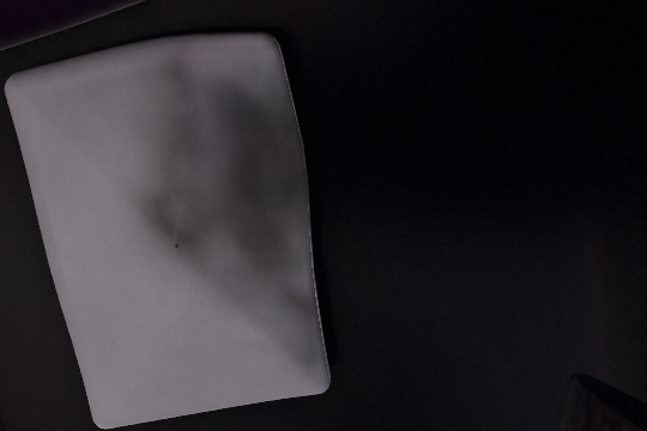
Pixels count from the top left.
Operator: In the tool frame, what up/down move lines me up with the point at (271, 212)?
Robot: Down 0.012 meters
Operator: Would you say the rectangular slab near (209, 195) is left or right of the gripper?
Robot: Left
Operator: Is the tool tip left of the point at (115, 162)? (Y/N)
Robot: N
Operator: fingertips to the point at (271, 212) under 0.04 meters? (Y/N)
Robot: N
